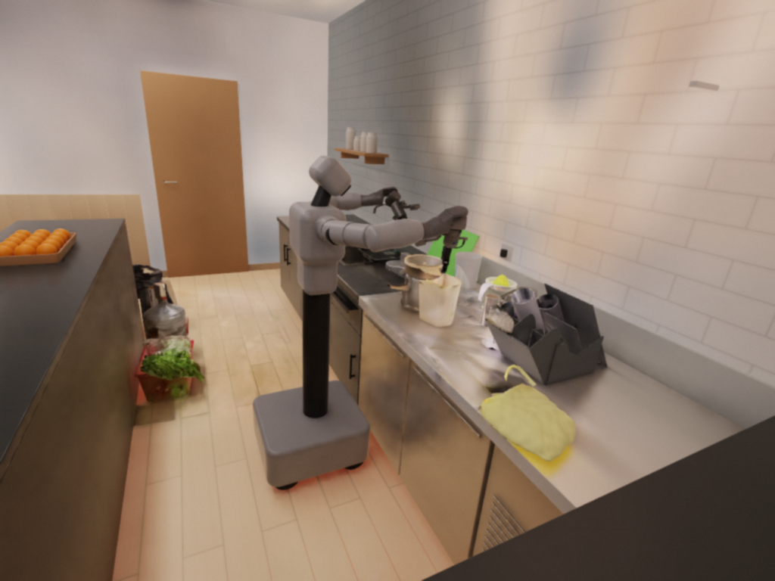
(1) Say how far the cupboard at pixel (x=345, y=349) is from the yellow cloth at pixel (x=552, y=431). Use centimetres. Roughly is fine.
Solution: 153 cm
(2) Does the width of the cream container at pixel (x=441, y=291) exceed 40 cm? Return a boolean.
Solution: false
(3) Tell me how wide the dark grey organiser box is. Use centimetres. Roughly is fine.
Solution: 37 cm
